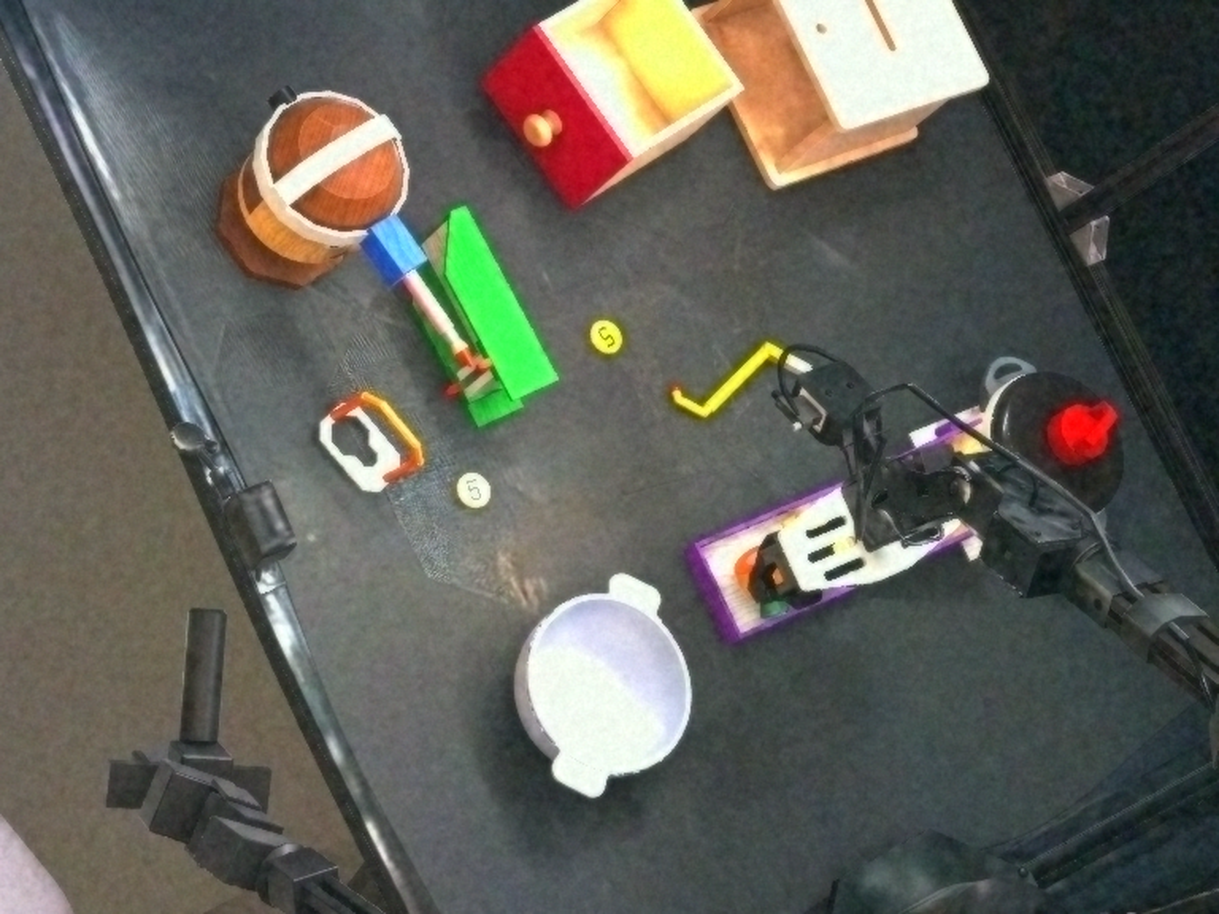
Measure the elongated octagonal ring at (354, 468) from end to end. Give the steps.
Actual size ≈ 6.2 cm
Edges: (338, 404), (399, 477)
Size in the image = √((399 − 338)² + (477 − 404)²) = 95 px
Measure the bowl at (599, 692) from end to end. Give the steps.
Actual size ≈ 12.1 cm
Edges: (560, 604), (650, 767)
Size in the image = √((650 − 560)² + (767 − 604)²) = 186 px
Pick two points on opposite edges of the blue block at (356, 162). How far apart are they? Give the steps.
Actual size ≈ 9.3 cm
Edges: (312, 239), (384, 114)
Size in the image = √((384 − 312)² + (239 − 114)²) = 144 px
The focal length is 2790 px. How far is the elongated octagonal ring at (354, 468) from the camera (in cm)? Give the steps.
Depth = focal length × actual size ÷ size in the image = 2790 × 6.2 ÷ 95 = 182.1 cm
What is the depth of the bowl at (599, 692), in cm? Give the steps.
Depth = focal length × actual size ÷ size in the image = 2790 × 12.1 ÷ 186 = 181.5 cm
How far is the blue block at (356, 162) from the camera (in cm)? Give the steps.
Depth = focal length × actual size ÷ size in the image = 2790 × 9.3 ÷ 144 = 180.2 cm
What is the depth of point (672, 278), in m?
2.008
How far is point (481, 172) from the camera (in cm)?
196.2
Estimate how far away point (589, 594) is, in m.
1.894
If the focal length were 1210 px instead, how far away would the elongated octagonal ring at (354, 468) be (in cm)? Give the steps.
Depth = focal length × actual size ÷ size in the image = 1210 × 6.2 ÷ 95 = 79.0 cm
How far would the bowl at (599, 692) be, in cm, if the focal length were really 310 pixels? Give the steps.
Depth = focal length × actual size ÷ size in the image = 310 × 12.1 ÷ 186 = 20.2 cm
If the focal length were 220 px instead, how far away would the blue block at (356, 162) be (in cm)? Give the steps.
Depth = focal length × actual size ÷ size in the image = 220 × 9.3 ÷ 144 = 14.2 cm
